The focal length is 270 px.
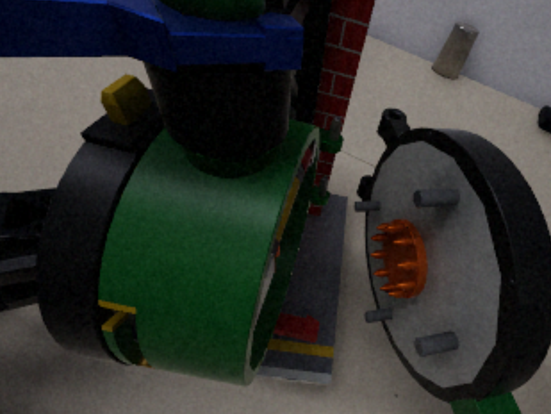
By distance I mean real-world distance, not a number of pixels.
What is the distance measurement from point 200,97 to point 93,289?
1.94 inches

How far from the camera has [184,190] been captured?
0.068m

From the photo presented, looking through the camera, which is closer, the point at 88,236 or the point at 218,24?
the point at 218,24

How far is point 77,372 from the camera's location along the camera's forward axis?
0.176 metres

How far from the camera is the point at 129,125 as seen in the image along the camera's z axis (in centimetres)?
7.5

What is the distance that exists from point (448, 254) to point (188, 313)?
0.229 ft

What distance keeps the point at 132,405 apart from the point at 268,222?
0.520 ft

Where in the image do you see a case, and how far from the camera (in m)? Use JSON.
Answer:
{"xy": [197, 316], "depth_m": 0.067}

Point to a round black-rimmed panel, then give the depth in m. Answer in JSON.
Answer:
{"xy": [446, 298], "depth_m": 0.068}

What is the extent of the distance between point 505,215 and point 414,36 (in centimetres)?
63.4

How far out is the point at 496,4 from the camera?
1.279ft

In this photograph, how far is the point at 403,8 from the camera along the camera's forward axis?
0.489m

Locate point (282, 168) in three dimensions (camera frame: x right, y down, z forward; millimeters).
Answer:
(4, -9, 69)

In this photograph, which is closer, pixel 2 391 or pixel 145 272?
pixel 145 272

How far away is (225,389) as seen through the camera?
16.3cm

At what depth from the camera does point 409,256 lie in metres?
0.083

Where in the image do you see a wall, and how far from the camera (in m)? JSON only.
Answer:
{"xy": [343, 45], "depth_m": 0.125}

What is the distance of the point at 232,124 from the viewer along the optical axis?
0.179 feet

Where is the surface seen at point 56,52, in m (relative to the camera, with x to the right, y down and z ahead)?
(-0.027, -0.020, 0.046)

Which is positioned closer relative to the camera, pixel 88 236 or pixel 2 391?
pixel 88 236
